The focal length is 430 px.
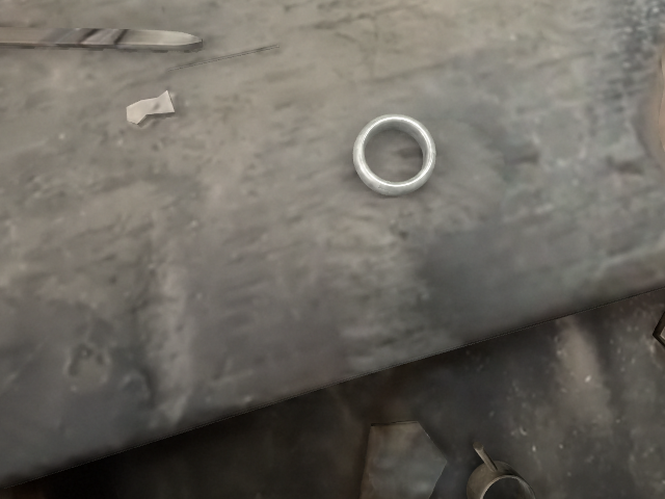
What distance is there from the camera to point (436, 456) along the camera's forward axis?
0.197 metres

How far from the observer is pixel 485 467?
19.6cm

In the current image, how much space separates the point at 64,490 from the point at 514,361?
0.651ft

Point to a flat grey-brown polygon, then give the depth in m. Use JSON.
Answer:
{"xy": [391, 461], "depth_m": 0.197}

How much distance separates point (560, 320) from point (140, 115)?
0.655 ft

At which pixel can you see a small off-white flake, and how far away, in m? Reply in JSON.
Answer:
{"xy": [164, 107], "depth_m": 0.112}

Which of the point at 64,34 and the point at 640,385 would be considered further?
the point at 640,385

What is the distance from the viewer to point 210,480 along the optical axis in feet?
0.659

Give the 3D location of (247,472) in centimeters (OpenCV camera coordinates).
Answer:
(-3.9, 10.3, 20.1)

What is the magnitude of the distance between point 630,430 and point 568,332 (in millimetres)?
55

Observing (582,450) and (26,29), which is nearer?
(26,29)

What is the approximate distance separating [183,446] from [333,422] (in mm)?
69

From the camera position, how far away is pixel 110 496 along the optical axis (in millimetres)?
189

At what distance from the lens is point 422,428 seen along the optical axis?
200 millimetres

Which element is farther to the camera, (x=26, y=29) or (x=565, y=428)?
(x=565, y=428)

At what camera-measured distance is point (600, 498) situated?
0.662 feet

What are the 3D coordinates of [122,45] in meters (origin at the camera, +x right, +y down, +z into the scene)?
(-0.055, -0.053, 0.114)

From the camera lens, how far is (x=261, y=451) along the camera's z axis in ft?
0.664

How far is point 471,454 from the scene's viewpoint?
0.203 m
